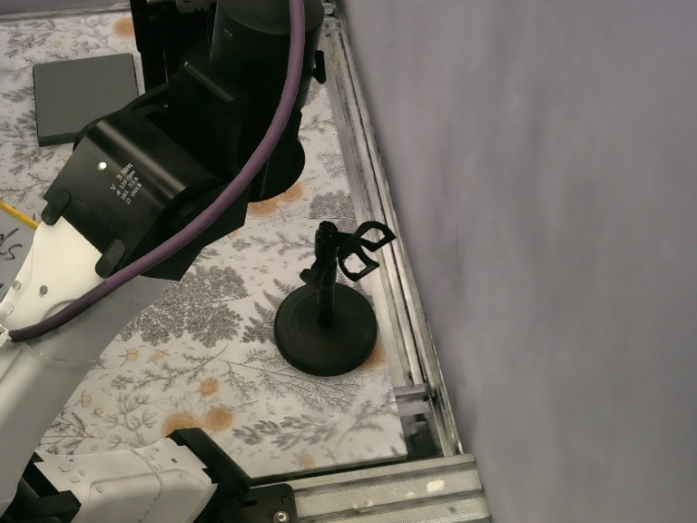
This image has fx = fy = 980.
How far is the black stand at pixel (309, 334) to the surface at (333, 502) (mm)?
Answer:
184 mm.
How far does the black stand at pixel (309, 334) lie from the point of view of this shot (mm)?
Answer:
1065 mm.
Say how far the surface at (277, 399) is from the surface at (328, 360). Use mm.
Answer:
68 mm.
In this picture, how far from the camera is the surface at (333, 502) (mm)?
Answer:
987 mm.
How far is the surface at (19, 399) from where the picture was taken (mm)?
Answer:
522 mm.
Guess how far the surface at (328, 360) is from the lens. Use mm.
Answer:
1051 mm.
